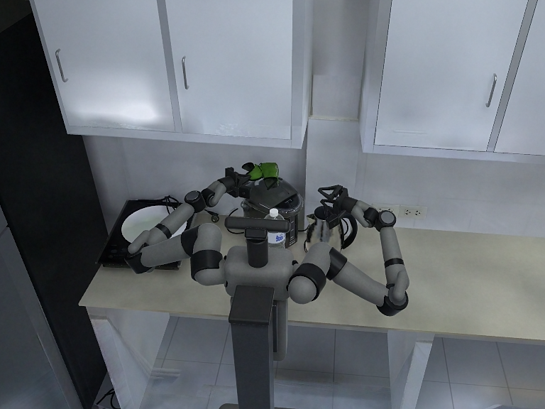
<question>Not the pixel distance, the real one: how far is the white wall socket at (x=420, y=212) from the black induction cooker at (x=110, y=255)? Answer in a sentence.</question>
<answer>The vector from the white wall socket at (x=420, y=212) to the black induction cooker at (x=110, y=255) has a length of 1.34 m.</answer>
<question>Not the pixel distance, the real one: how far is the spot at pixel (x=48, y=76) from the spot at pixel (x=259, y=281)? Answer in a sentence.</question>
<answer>The vector from the spot at pixel (x=48, y=76) to the spot at pixel (x=259, y=281) has a length of 1.15 m.</answer>
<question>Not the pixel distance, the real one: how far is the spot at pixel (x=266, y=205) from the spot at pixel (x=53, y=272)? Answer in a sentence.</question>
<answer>The vector from the spot at pixel (x=266, y=205) to the spot at pixel (x=53, y=272) has a length of 0.87 m.</answer>
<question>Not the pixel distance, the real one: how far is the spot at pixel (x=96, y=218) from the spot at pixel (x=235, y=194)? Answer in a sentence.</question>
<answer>The vector from the spot at pixel (x=96, y=218) to the spot at pixel (x=235, y=194) has a length of 0.84 m.</answer>
